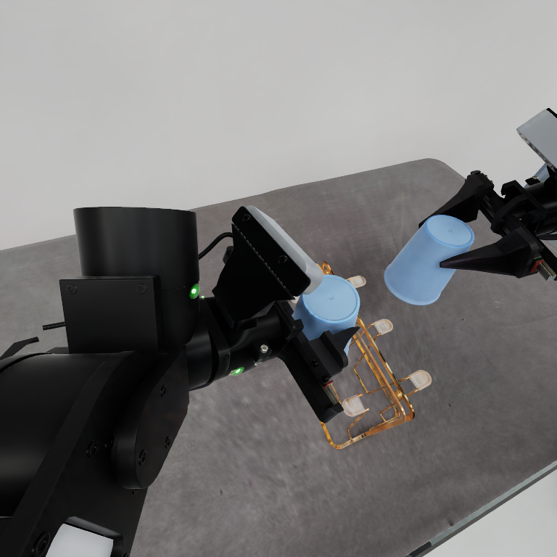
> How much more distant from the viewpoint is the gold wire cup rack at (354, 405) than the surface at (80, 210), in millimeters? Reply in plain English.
The gold wire cup rack at (354, 405) is more remote from the camera than the surface at (80, 210) by 194 millimetres.
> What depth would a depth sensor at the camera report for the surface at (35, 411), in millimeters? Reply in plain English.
The scene depth at the surface at (35, 411) is 79 millimetres.
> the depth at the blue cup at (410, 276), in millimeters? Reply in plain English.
From the lens, the blue cup at (410, 276) is about 359 millimetres away.
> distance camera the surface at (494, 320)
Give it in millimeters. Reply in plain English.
The picture puts the surface at (494, 320) at a depth of 554 millimetres.
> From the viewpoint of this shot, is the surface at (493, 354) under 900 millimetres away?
Yes.
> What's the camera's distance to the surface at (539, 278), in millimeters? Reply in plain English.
The distance from the camera to the surface at (539, 278) is 623 millimetres.
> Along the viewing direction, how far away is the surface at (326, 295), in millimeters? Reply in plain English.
From the lens, the surface at (326, 295) is about 261 millimetres away.
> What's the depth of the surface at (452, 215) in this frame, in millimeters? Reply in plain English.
The picture puts the surface at (452, 215) at a depth of 350 millimetres.
